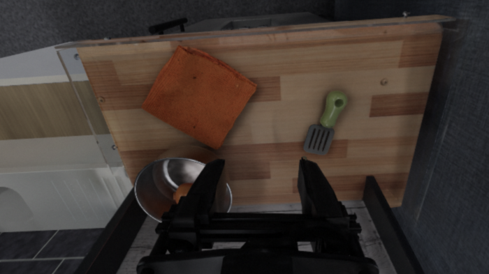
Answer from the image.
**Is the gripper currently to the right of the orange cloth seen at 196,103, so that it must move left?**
yes

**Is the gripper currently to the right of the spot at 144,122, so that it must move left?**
yes

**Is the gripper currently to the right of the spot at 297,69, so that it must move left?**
no

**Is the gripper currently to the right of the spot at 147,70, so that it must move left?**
yes

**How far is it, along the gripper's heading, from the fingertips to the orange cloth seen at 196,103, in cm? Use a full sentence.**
Along the tool axis, the orange cloth seen at 196,103 sits beyond the tool tip by 13.0 cm.

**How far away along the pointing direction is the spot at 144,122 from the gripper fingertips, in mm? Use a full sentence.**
The axial distance from the jaws to the spot at 144,122 is 142 mm.

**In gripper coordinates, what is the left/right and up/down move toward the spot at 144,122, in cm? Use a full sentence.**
To center the spot at 144,122 on the tool axis, the gripper moves 15.1 cm left and 3.3 cm down.

